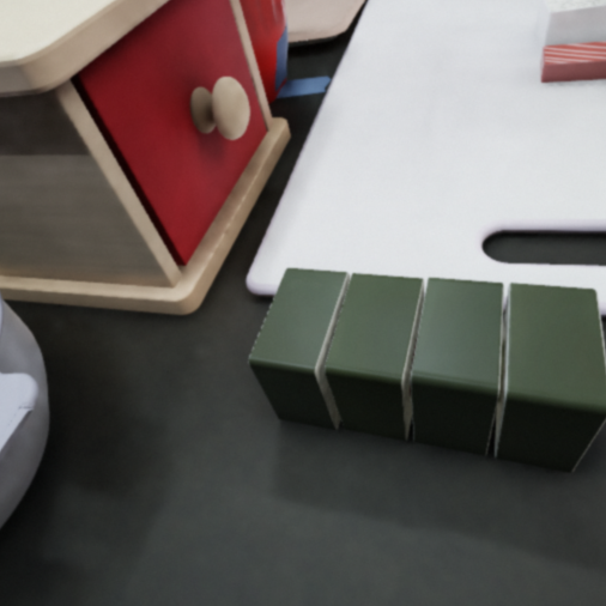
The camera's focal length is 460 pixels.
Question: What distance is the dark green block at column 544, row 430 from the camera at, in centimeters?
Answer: 11.3 cm

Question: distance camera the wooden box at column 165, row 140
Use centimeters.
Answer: 18.1 cm

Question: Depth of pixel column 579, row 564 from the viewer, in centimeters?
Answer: 11.4 cm

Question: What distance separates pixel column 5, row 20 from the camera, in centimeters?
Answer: 14.6 cm

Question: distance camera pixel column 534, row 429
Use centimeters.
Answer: 11.4 cm

